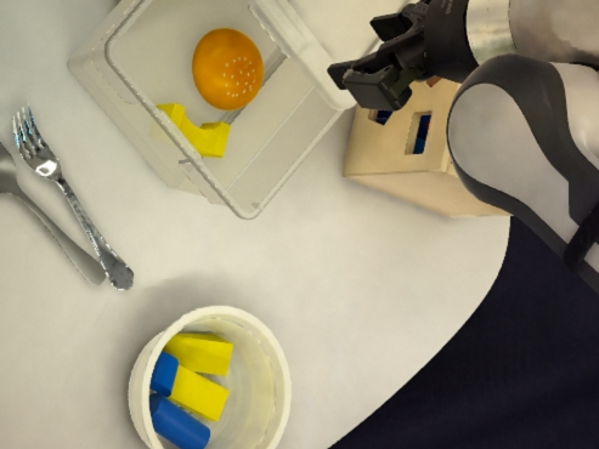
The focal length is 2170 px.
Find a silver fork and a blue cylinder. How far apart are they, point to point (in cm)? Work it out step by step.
Silver fork: at (35, 163), depth ~ 180.2 cm
Blue cylinder: at (169, 415), depth ~ 185.2 cm
Offset across the image ~ 23.8 cm
Depth offset = 185.2 - 180.2 = 5.0 cm
Total distance = sqrt(offset across the image**2 + depth offset**2) = sqrt(23.8**2 + 5.0**2) = 24.3 cm
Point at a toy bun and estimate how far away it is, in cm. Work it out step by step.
Position in the image: (225, 51)
Edges: (227, 28), (227, 110)
Size in pixels = 110 - 28 = 82 px
Real size ~ 7.2 cm
Depth = focal length * real size / size in pixels = 2170 * 7.2 / 82 = 190.5 cm
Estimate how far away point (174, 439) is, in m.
1.86
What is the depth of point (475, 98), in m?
1.43
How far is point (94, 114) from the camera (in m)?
1.84
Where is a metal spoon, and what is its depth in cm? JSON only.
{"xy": [7, 164], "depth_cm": 178.4}
